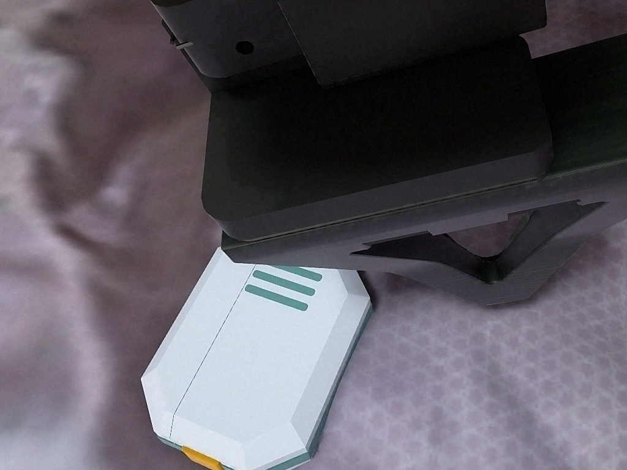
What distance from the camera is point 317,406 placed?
0.153 meters

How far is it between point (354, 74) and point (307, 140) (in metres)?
0.011

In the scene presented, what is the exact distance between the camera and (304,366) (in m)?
0.155

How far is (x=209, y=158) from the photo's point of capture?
96 mm

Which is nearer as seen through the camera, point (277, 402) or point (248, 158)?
point (248, 158)

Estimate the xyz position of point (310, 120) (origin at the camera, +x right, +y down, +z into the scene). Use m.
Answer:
(0.000, -0.016, 0.092)

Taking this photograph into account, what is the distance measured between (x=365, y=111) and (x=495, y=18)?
2.0 cm

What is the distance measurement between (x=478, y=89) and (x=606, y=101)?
0.053 feet

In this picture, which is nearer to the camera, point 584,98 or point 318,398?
point 584,98

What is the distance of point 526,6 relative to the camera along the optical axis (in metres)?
0.082

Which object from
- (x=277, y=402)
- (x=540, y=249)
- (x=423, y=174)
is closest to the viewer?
(x=423, y=174)

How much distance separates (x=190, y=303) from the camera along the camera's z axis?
17.0cm

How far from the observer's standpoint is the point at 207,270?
177 mm

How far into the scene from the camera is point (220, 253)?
17.7 cm

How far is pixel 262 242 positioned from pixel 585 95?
0.153ft

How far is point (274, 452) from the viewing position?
14.8 centimetres

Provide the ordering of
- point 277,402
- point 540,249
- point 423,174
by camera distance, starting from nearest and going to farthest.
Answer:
point 423,174 < point 540,249 < point 277,402

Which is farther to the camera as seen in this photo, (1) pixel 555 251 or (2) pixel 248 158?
(1) pixel 555 251

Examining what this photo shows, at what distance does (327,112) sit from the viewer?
9.2cm

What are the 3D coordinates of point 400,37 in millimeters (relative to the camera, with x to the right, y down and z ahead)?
(11, -26, 86)

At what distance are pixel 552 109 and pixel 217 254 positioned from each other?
112 mm

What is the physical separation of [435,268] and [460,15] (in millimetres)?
59

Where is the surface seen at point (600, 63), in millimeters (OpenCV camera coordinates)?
(38, -23, 87)
